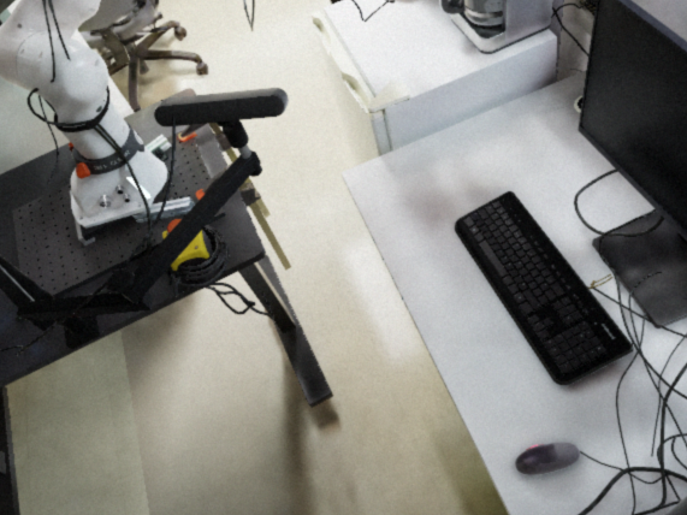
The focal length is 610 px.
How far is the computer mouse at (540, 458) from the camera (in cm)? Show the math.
Physical size ~ 11.5 cm
Edge pixels: (514, 463), (579, 453)
Size in the image = sqrt((579 - 514)**2 + (463 - 453)**2) = 66 px
Depth = focal length * physical size / size in the image = 610 * 11.5 / 66 = 106.3 cm
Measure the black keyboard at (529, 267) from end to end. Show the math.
Physical size ~ 44.7 cm
Edge pixels: (487, 202), (597, 370)
Size in the image = sqrt((597 - 487)**2 + (370 - 202)**2) = 201 px
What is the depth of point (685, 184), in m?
1.025
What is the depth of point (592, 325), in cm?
120.0
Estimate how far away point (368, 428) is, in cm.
190.6
